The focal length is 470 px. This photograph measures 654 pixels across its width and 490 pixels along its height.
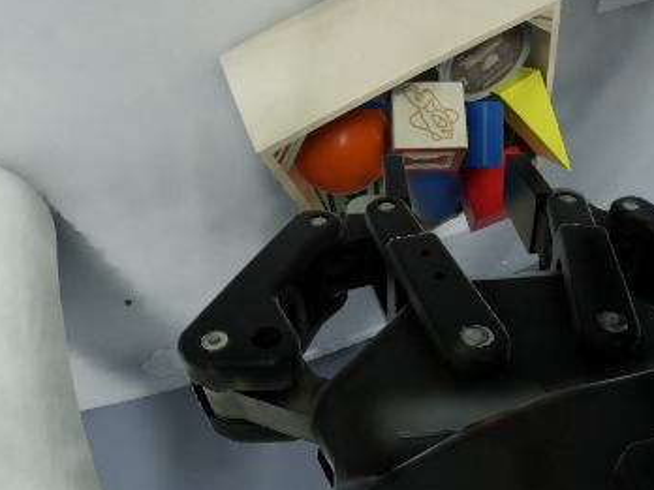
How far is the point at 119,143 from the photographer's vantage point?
0.206 m

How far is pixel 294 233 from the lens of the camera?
0.119m

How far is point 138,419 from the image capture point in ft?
1.494

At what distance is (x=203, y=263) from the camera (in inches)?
12.43

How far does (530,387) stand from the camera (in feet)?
0.239

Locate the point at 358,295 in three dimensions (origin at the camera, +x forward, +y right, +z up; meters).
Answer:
(0.441, 0.028, -0.047)

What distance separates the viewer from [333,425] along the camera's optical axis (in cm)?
7.4

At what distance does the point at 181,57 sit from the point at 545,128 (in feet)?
0.563

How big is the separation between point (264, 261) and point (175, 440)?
1.389 ft

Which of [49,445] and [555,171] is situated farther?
[555,171]

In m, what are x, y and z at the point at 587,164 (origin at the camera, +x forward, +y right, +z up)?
(0.459, 0.285, 0.083)

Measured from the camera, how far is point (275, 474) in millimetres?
452

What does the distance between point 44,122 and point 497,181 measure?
0.719 feet

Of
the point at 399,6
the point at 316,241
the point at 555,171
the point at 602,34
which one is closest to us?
the point at 316,241

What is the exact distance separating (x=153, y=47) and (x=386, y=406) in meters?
0.165

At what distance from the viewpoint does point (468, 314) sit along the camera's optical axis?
8.2 centimetres

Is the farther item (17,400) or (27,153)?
(27,153)

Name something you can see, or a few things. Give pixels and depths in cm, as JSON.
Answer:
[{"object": "block", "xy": [421, 143], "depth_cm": 17.9}]
